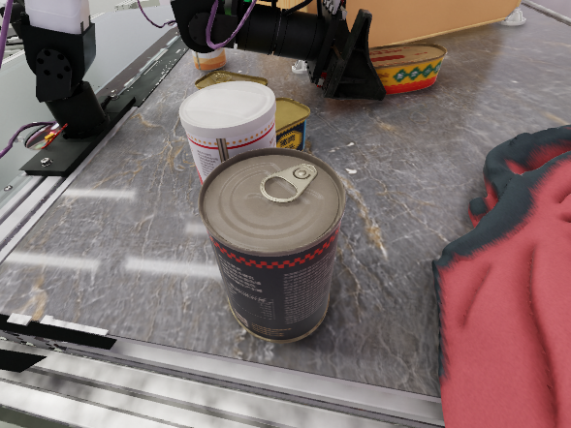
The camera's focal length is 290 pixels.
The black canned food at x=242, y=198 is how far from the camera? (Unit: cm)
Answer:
14.9 centimeters
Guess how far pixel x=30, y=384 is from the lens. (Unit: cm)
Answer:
21.5 centimeters
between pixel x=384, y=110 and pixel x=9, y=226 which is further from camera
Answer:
Pixel x=384, y=110
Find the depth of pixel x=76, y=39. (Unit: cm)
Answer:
25.3 centimeters
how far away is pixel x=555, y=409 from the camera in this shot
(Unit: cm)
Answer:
17.2 centimeters
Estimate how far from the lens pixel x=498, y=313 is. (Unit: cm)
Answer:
19.5 centimeters
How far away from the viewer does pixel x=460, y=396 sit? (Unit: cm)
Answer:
18.4 centimeters
